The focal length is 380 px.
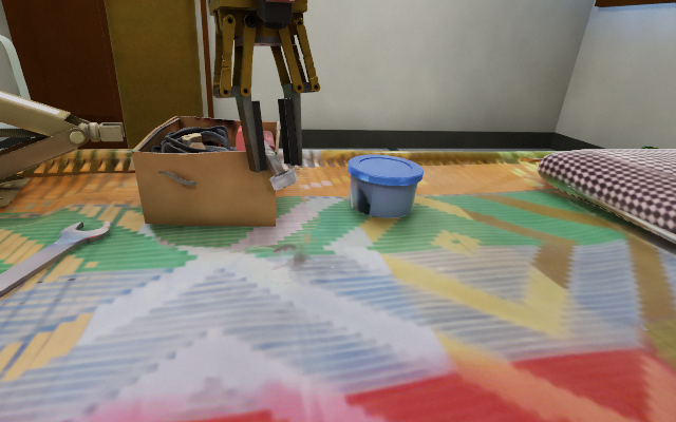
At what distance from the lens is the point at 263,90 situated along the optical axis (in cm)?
222.3

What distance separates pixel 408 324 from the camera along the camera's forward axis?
306 millimetres

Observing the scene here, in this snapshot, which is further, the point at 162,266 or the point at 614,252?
the point at 614,252

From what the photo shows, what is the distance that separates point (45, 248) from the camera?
365 mm

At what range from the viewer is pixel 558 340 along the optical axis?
11.81 inches

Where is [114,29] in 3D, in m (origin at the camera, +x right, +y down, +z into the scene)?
(-0.421, -0.344, 0.719)

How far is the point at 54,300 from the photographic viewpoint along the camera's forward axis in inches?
12.05

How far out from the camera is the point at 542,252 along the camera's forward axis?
0.439m

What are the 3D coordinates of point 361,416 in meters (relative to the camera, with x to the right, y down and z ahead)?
(0.014, 0.125, 0.231)

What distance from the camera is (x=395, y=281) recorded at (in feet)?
1.190

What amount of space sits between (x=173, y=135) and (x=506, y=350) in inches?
16.35

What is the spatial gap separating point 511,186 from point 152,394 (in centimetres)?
59.8

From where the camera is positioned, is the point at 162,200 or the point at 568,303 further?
the point at 162,200

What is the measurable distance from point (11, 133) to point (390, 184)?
0.462m

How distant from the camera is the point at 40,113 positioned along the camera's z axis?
0.451 metres

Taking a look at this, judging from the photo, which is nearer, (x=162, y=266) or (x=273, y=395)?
(x=273, y=395)

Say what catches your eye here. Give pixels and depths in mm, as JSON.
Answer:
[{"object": "blue lidded container", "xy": [386, 204], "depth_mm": 475}, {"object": "maroon checked pillow", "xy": [592, 172], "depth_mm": 555}, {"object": "silver ring spanner", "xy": [283, 175], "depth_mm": 361}, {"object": "white chair", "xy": [15, 68], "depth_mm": 1096}, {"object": "large silver open-end spanner", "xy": [38, 264], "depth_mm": 341}, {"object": "beige metal scissor jack", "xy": [62, 128], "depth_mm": 465}]

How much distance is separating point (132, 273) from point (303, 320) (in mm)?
168
